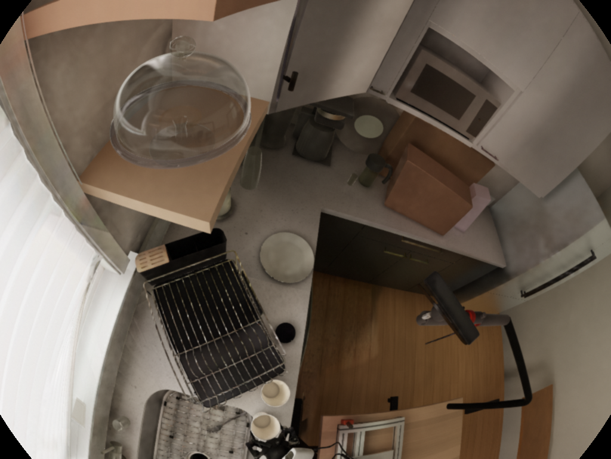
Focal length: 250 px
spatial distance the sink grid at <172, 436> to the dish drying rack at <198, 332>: 560 mm
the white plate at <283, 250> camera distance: 997 mm
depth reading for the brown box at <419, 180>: 1096 mm
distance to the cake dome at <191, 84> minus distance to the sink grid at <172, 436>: -351 mm
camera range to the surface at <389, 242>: 1426 mm
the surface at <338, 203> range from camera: 1221 mm
